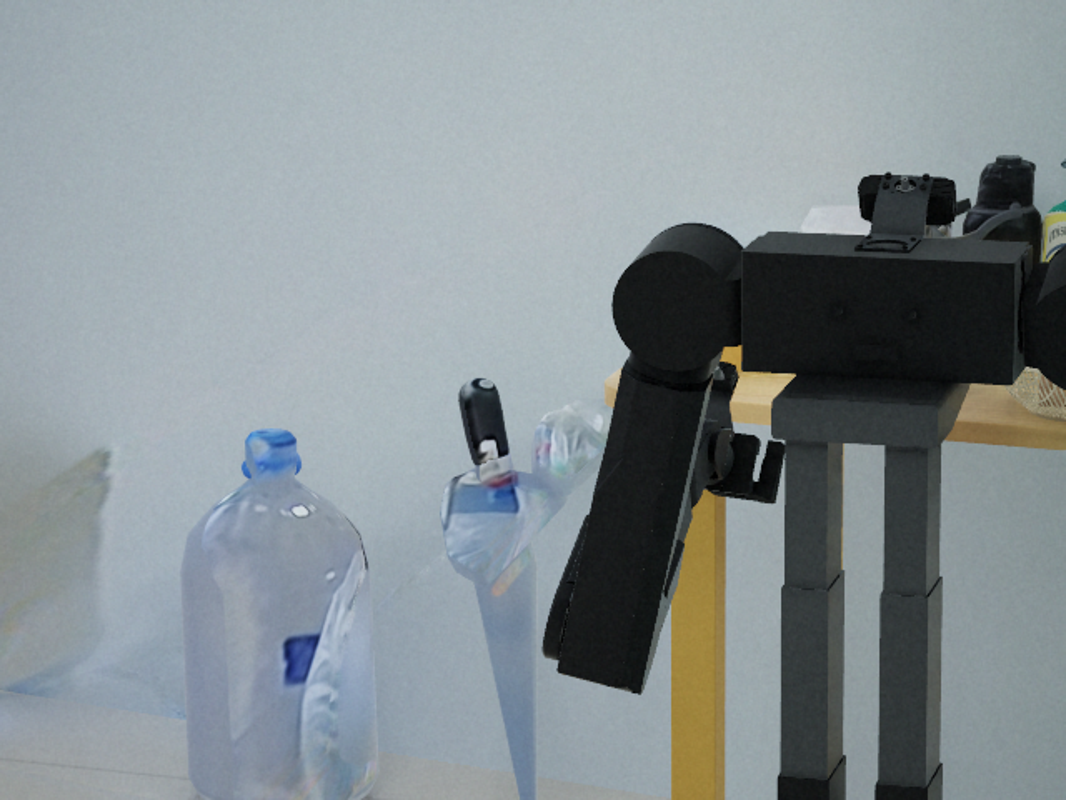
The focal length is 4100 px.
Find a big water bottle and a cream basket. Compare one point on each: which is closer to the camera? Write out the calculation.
Big water bottle: pixel (313, 617), depth ≈ 556.2 cm
Cream basket: pixel (1031, 404), depth ≈ 470.1 cm
Comparison: 470.1 < 556.2
Closer: cream basket
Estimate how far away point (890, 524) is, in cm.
379.1
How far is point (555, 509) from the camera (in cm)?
544.8
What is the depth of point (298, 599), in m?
5.549
